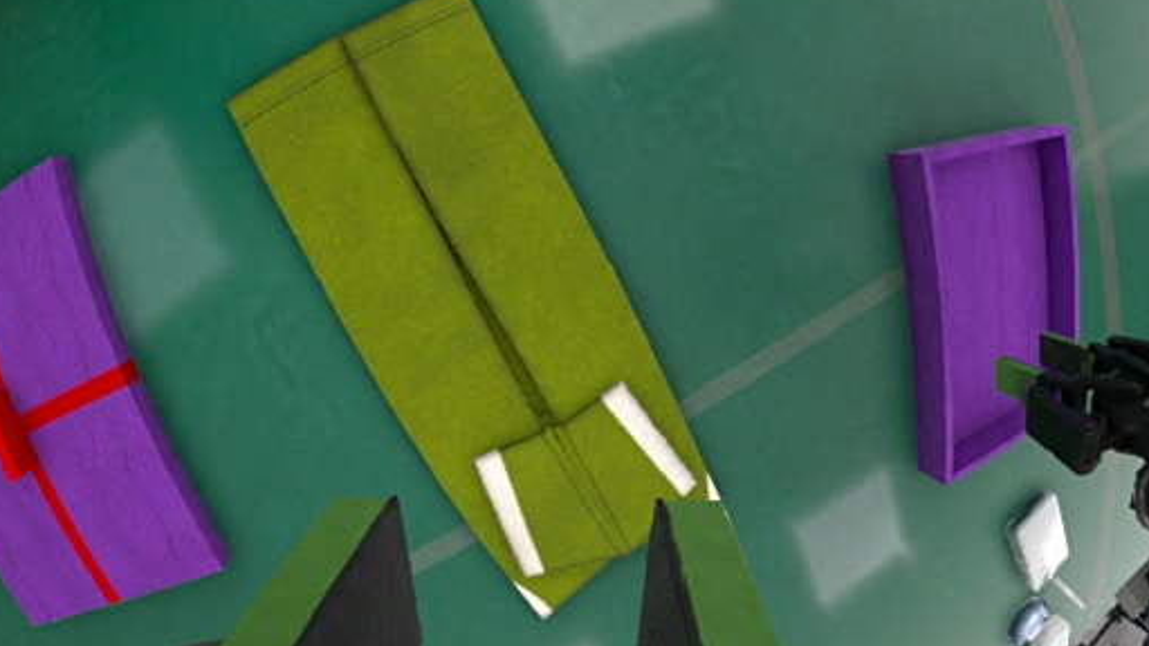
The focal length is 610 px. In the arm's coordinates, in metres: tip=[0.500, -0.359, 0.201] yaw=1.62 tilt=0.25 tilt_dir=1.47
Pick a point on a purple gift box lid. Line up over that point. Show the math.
Purple gift box lid: pixel (57, 474)
Where the gripper would land: (457, 283)
Gap right in the picture ≈ -0.293 m
Gap up in the picture ≈ -0.097 m
Picture right, in the arm's axes = (cos(yaw), sin(yaw)) = (cos(1.62), sin(1.62)) = (-0.049, 0.999)
Picture up, in the arm's axes = (-sin(yaw), cos(yaw)) = (-0.999, -0.049)
Move = gap right · picture right + gap up · picture up = -0.293 · (-0.049, 0.999) + (-0.097) · (-0.999, -0.049) = (0.111, -0.288) m
Target = tip + move = (0.500, -0.359) + (0.111, -0.288) = (0.611, -0.647) m
Length of the move = √(0.111² + (-0.288)²) = 0.309 m
Already lined up (within 0.02 m)? 0.309 ≥ 0.02, so no
